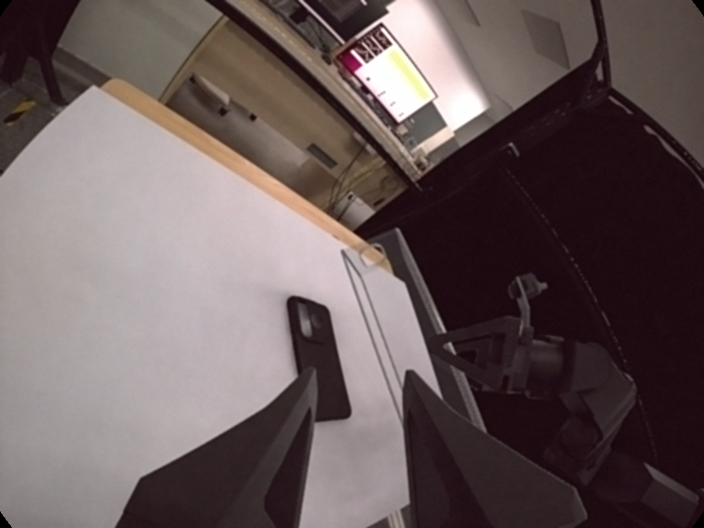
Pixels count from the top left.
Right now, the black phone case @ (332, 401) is 25 cm from the gripper tips.
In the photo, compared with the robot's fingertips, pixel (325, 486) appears lower.
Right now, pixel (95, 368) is 20 cm from the gripper tips.
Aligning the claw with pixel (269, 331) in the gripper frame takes 11 cm to the left and 11 cm down.
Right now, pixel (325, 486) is 25 cm from the gripper tips.
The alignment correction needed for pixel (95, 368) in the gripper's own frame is 19 cm to the left and 5 cm down.
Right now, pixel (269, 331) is 24 cm from the gripper tips.
